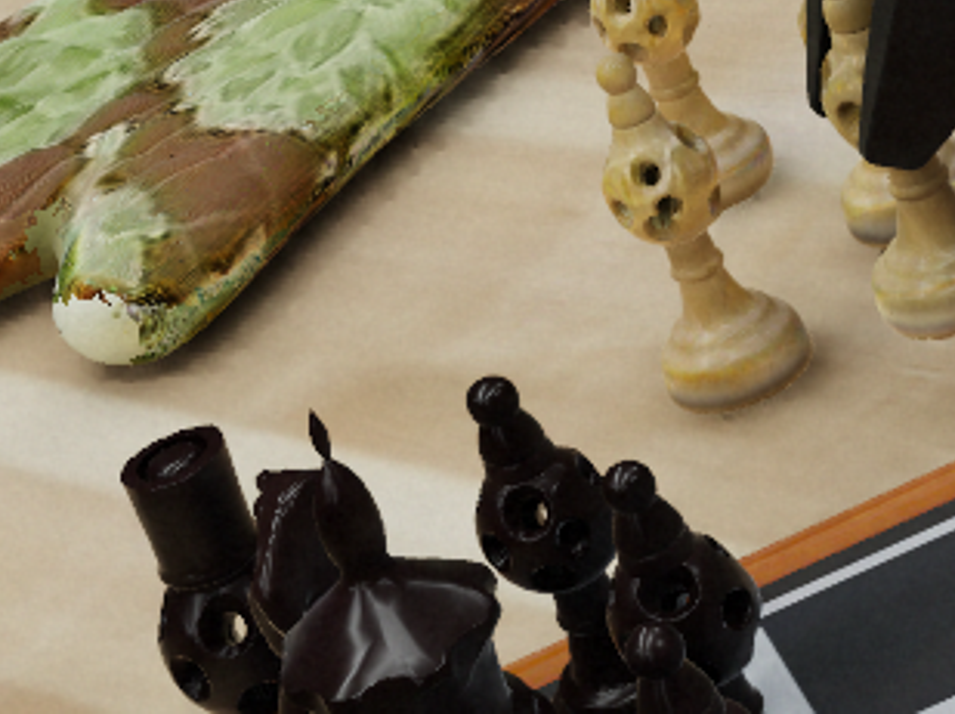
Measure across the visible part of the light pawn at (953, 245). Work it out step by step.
Physical span ≈ 2.5 cm
Edges: (953, 188), (953, 336)
Apparent span = 336 - 188 = 148 px
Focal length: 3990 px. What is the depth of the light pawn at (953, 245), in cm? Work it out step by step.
Distance from the camera = focal length × physical span / apparent span = 3990 × 2.5 / 148 = 67.4 cm
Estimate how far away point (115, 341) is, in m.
0.83
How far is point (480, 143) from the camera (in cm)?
88.1
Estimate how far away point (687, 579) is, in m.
0.55
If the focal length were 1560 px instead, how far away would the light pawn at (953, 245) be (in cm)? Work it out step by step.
Distance from the camera = focal length × physical span / apparent span = 1560 × 2.5 / 148 = 26.4 cm
